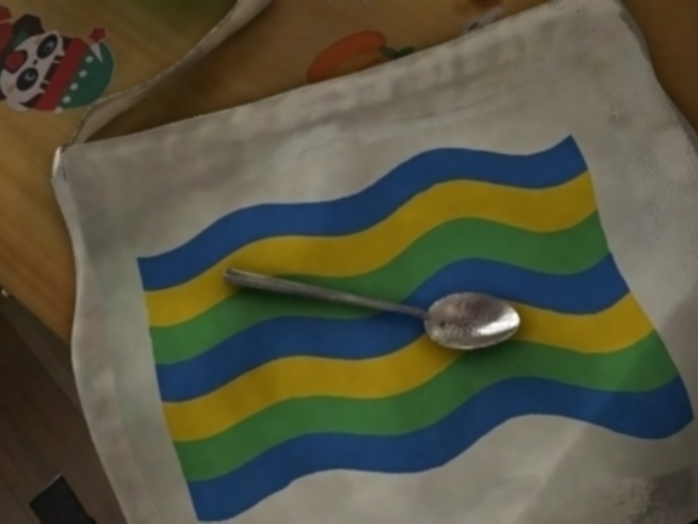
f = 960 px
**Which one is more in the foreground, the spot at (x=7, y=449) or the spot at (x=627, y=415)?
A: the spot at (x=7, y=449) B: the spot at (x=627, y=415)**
B

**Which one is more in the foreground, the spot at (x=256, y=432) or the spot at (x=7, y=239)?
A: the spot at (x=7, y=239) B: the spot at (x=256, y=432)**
B

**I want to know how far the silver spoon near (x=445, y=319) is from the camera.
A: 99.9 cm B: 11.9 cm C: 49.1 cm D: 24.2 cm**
C

